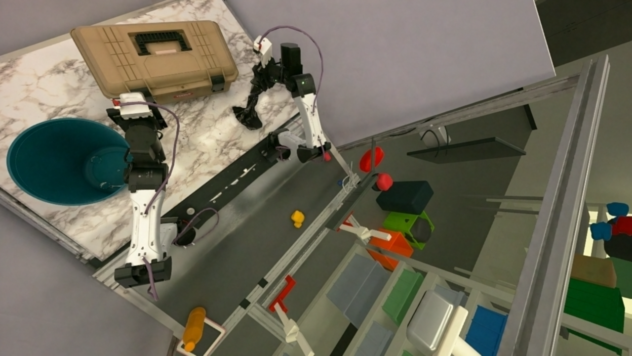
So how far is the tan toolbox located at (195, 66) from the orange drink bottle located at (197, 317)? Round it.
That's roughly 99 cm.
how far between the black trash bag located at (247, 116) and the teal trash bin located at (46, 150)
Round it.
Approximately 66 cm.
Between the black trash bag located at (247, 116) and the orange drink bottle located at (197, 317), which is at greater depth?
The black trash bag, it's more distant.
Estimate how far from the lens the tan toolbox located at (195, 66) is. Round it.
Approximately 74 cm.
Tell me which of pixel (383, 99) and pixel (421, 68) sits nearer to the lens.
Pixel (421, 68), it seems.
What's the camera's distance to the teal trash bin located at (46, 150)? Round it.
That's 58 cm.
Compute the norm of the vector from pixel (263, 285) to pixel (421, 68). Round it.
Best guess: 117 cm.
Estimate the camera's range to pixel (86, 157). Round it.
74 cm or so.
